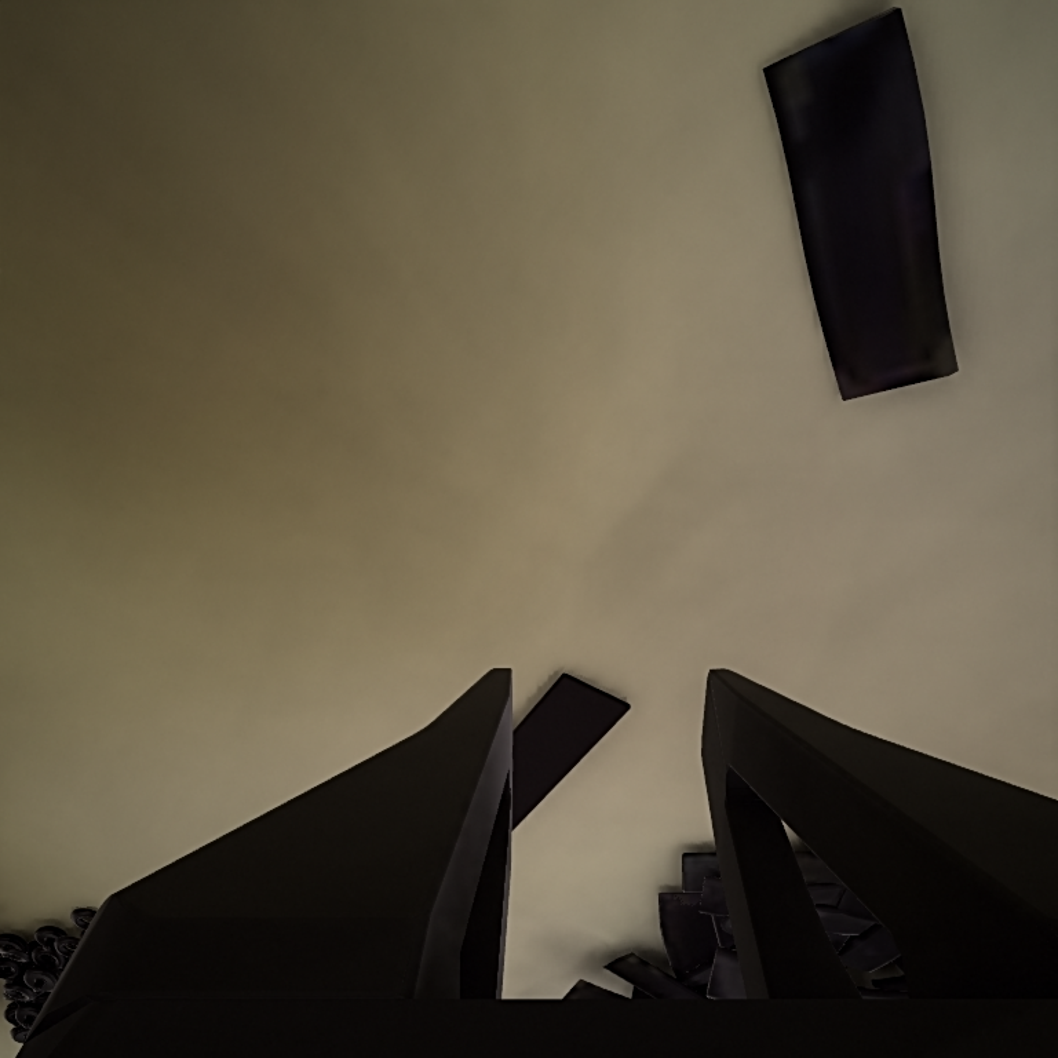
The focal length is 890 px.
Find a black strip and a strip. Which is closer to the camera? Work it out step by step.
Black strip: pixel (564, 714), depth ≈ 16.9 cm
Strip: pixel (887, 277), depth ≈ 11.8 cm
Compare the depths: 11.8 < 16.9
Closer to the camera: strip
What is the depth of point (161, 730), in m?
0.183
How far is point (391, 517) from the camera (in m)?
0.149
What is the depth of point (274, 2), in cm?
10.7
